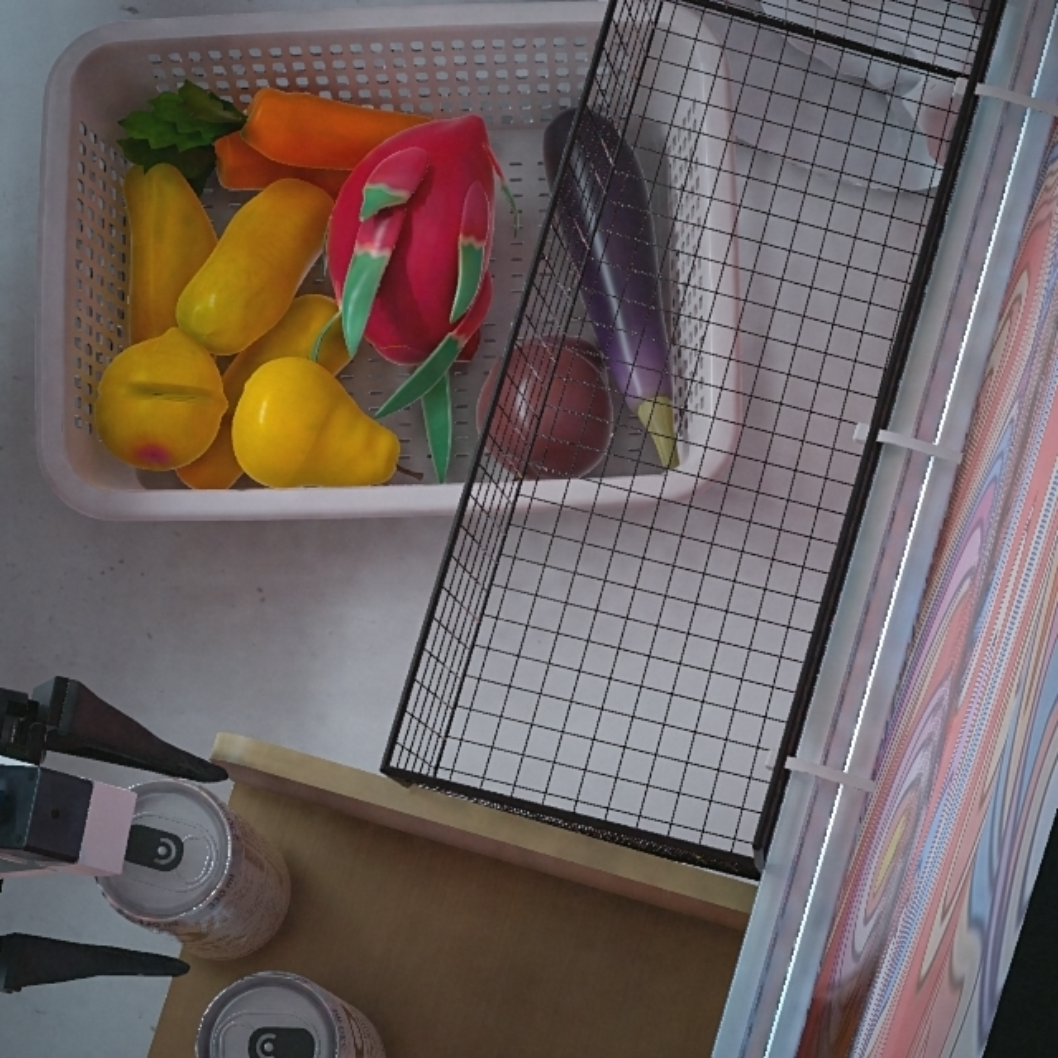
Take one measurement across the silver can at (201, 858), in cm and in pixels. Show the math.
True span ~ 5.7 cm
Edges: (161, 936), (229, 807)
Span in pixels = sqrt((229 - 161)**2 + (936 - 807)**2) = 146 px
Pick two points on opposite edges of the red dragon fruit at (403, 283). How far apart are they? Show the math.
True span ~ 9.2 cm
Edges: (322, 259), (489, 308)
Span in pixels = sqrt((489 - 322)**2 + (308 - 259)**2) = 174 px
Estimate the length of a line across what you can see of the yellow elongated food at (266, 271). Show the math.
True span ~ 4.7 cm
Edges: (220, 240), (295, 291)
Span in pixels = sqrt((295 - 220)**2 + (291 - 240)**2) = 91 px
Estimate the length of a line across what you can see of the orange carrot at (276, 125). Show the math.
True span ~ 3.6 cm
Edges: (272, 160), (281, 91)
Span in pixels = sqrt((281 - 272)**2 + (160 - 91)**2) = 70 px
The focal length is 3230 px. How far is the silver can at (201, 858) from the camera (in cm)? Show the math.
Distance = focal length * true span / span in pixels = 3230 * 5.7 / 146 = 126.1 cm
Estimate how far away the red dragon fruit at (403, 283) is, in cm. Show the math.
Distance = focal length * true span / span in pixels = 3230 * 9.2 / 174 = 170.8 cm
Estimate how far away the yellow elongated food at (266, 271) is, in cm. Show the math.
Distance = focal length * true span / span in pixels = 3230 * 4.7 / 91 = 166.8 cm
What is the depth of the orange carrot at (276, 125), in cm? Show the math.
Distance = focal length * true span / span in pixels = 3230 * 3.6 / 70 = 166.1 cm
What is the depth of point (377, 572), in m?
1.696
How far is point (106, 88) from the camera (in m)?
1.686
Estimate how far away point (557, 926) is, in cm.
132.9
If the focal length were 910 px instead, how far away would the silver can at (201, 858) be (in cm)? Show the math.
Distance = focal length * true span / span in pixels = 910 * 5.7 / 146 = 35.5 cm
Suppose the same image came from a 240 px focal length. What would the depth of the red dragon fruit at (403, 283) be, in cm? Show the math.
Distance = focal length * true span / span in pixels = 240 * 9.2 / 174 = 12.7 cm
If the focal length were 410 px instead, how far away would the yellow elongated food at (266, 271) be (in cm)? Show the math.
Distance = focal length * true span / span in pixels = 410 * 4.7 / 91 = 21.2 cm
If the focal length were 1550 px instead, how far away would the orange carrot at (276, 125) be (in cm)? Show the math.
Distance = focal length * true span / span in pixels = 1550 * 3.6 / 70 = 79.7 cm
